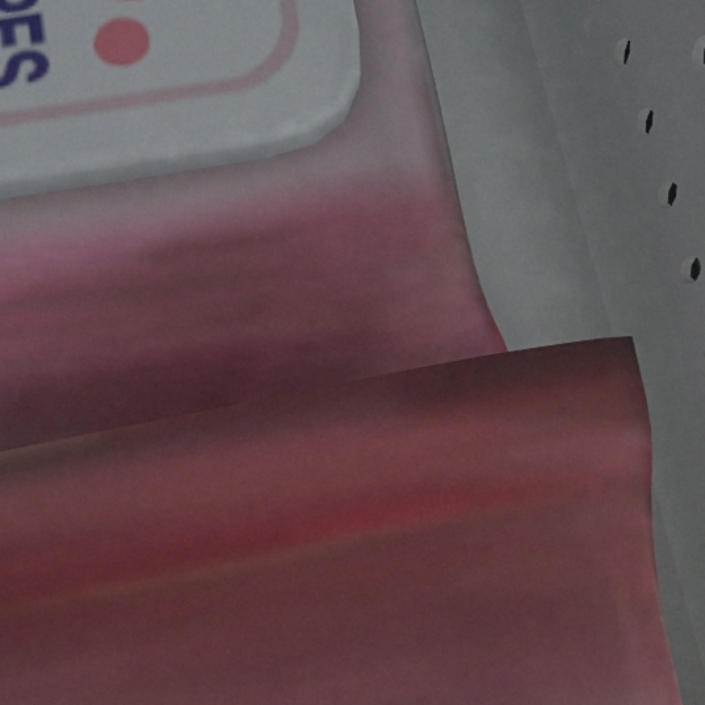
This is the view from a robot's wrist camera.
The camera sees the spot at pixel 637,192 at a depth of 175 millimetres.
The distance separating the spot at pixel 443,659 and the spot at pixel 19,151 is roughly 90 millimetres.
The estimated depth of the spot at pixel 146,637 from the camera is 94 millimetres.
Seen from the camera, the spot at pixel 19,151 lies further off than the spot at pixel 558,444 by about 37 millimetres.
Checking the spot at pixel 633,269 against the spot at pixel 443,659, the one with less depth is the spot at pixel 443,659.
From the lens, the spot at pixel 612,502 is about 104 millimetres away.
